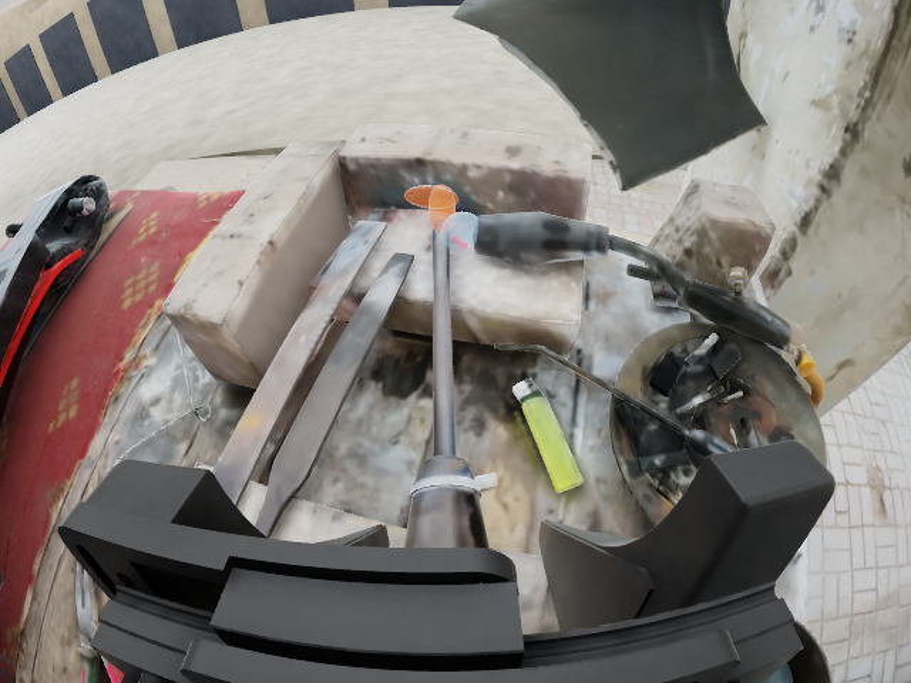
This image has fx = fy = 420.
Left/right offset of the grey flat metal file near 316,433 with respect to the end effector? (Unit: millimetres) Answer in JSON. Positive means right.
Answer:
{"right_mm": -76}
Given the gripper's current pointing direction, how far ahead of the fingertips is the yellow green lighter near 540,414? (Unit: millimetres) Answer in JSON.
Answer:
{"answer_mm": 122}
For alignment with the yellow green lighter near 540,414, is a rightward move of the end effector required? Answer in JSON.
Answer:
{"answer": true}
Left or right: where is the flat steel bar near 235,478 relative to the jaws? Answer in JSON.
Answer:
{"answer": "left"}
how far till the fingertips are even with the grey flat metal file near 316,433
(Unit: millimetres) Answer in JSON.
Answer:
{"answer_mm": 67}
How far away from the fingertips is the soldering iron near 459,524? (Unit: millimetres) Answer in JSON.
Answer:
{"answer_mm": 5}
